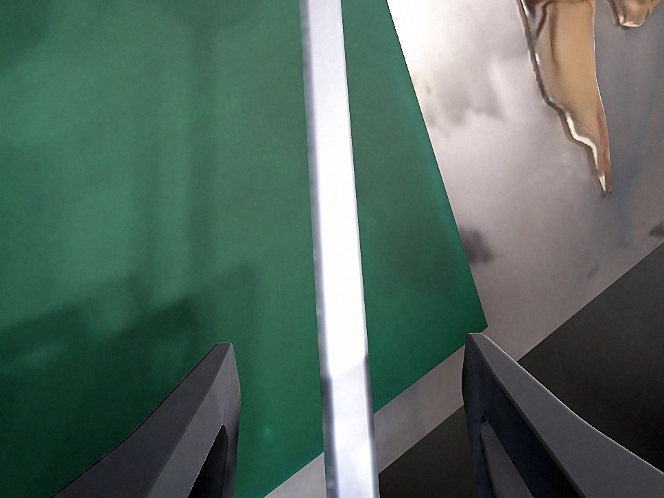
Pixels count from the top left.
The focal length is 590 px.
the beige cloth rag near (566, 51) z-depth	34.1cm
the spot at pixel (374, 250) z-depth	28.0cm
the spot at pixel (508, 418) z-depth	8.5cm
